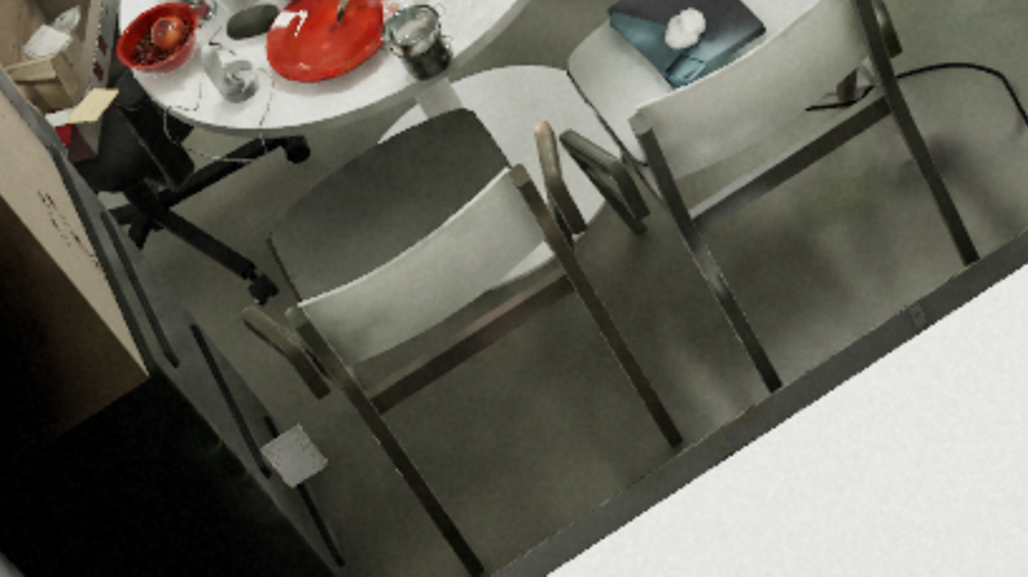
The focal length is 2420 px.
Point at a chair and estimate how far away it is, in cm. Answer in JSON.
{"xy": [792, 59], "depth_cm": 398.8}
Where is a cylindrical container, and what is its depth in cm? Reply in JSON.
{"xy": [432, 59], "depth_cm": 414.8}
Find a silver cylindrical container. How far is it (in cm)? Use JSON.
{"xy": [416, 34], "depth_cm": 419.6}
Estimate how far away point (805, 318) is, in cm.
451.0
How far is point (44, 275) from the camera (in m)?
3.449
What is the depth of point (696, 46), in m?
4.371
